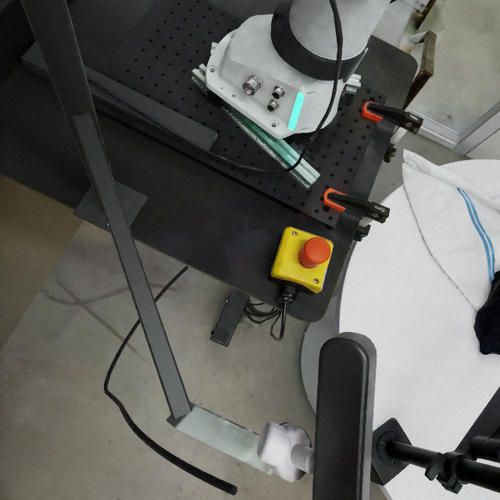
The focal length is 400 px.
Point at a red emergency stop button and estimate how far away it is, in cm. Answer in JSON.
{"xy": [311, 248], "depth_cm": 52.6}
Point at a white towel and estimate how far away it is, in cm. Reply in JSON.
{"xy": [451, 224], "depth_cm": 85.6}
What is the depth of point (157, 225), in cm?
60.1
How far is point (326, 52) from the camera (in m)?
0.507
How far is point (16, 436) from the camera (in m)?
1.191
